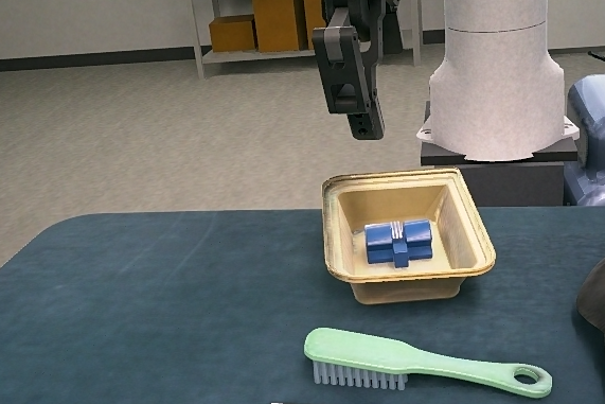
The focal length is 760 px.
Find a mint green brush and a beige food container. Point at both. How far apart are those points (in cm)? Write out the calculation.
Mint green brush: pixel (323, 345), depth ≈ 52.1 cm
Beige food container: pixel (372, 282), depth ≈ 58.0 cm
Offset in the image plane ≈ 5.3 cm
Depth offset = 58.0 - 52.1 = 5.9 cm
Total distance = sqrt(offset in the image plane^2 + depth offset^2) = sqrt(5.3^2 + 5.9^2) = 7.9 cm
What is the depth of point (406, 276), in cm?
55.9
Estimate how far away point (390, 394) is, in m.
0.50
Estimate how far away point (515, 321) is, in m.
0.56
